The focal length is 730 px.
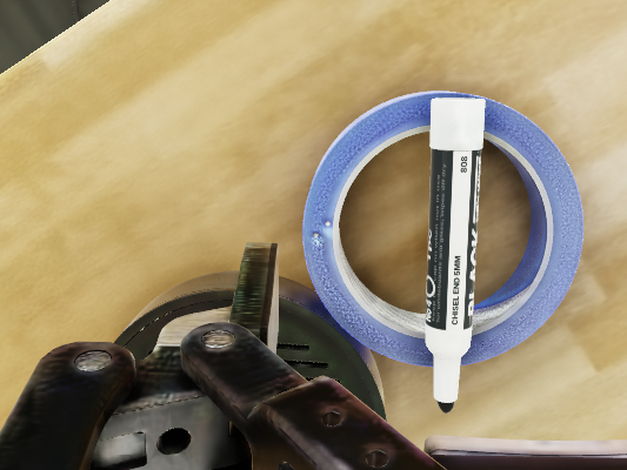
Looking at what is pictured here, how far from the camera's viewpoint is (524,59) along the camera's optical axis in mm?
279

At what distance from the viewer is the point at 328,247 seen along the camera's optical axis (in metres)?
0.27

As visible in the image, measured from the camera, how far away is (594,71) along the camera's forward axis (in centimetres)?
27.9

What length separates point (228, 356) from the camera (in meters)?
0.11

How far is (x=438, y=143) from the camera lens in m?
0.25

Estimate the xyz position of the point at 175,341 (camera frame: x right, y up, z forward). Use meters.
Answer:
(-0.024, -0.018, 0.125)

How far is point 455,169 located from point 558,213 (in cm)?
4.7

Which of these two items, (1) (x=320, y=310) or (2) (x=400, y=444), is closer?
(2) (x=400, y=444)

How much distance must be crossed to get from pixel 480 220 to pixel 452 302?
0.164 ft

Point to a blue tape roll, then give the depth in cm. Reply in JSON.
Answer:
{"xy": [327, 268], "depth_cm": 27.3}

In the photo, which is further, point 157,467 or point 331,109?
point 331,109

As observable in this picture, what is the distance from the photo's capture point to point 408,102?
0.26 m

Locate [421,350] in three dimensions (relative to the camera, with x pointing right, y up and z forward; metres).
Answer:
(0.041, -0.044, 0.279)

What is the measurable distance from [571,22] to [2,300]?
255 mm

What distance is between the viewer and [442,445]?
9.8 centimetres

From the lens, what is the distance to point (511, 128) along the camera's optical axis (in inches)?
10.22

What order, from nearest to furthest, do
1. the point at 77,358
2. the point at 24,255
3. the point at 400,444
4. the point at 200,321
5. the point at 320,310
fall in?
the point at 400,444 < the point at 77,358 < the point at 200,321 < the point at 320,310 < the point at 24,255

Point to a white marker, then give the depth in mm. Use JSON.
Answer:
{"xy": [458, 187], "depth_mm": 248}

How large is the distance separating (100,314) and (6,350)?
45 mm
